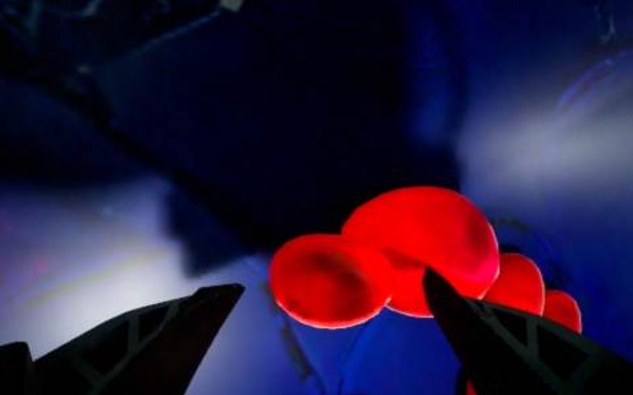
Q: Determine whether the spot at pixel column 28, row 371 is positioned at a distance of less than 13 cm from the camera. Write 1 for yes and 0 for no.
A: 1
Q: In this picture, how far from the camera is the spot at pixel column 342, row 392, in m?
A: 0.171 m
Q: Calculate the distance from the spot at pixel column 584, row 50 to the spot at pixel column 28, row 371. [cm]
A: 34.9 cm
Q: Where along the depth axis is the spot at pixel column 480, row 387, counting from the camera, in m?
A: 0.077 m
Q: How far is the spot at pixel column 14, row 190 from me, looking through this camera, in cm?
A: 12.9 cm
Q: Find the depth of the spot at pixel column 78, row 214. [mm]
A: 135 mm
